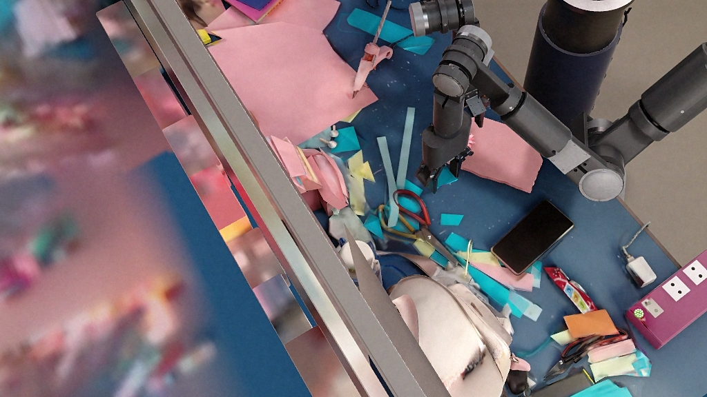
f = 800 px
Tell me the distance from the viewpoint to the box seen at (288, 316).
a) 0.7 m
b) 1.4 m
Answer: b
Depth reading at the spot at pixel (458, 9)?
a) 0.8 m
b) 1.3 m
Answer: b
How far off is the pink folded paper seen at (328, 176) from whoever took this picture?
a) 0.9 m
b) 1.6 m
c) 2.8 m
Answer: b
